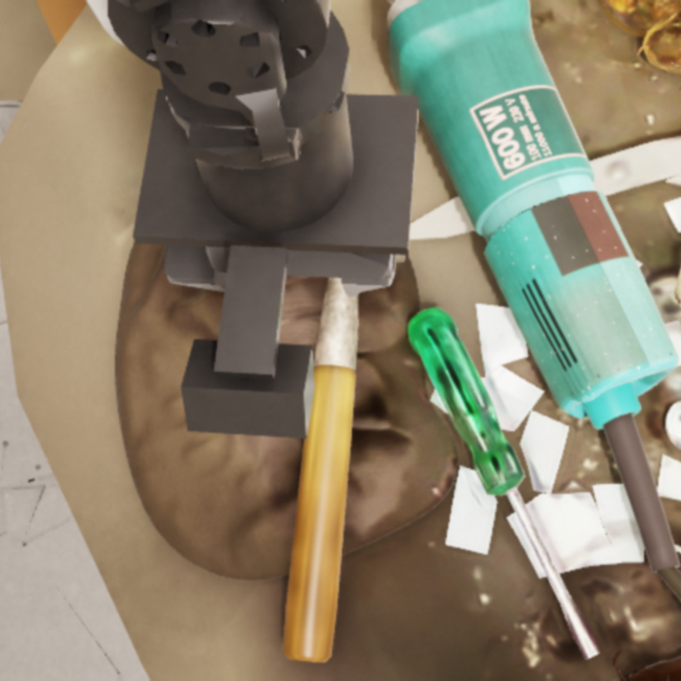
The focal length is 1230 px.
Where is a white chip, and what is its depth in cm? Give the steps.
Location: (538, 451)
Edge pixels: (532, 481), (549, 418)
Size in the image = √((549 − 532)² + (481 − 418)²) = 65 px
True size ≈ 3.4 cm
Distance from the camera = focal length × true size ÷ size in the image = 1230 × 3.4 ÷ 65 = 64.3 cm
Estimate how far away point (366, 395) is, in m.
0.632
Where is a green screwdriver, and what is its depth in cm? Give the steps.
Location: (456, 373)
Edge pixels: (421, 310), (594, 655)
Size in the image = √((594 − 421)² + (655 − 310)²) = 386 px
True size ≈ 18.8 cm
Distance from the camera = focal length × true size ÷ size in the image = 1230 × 18.8 ÷ 386 = 59.9 cm
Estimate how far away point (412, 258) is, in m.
0.670
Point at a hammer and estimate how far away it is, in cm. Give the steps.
Location: (309, 603)
Edge pixels: (300, 467), (347, 472)
Size in the image = √((347 − 300)² + (472 − 467)²) = 47 px
True size ≈ 2.3 cm
Distance from the camera = focal length × true size ÷ size in the image = 1230 × 2.3 ÷ 47 = 60.2 cm
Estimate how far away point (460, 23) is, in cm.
62.3
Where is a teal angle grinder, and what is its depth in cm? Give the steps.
Location: (494, 85)
Edge pixels: (428, 131), (554, 83)
Size in the image = √((554 − 428)² + (131 − 83)²) = 135 px
True size ≈ 6.8 cm
Distance from the camera = focal length × true size ÷ size in the image = 1230 × 6.8 ÷ 135 = 62.0 cm
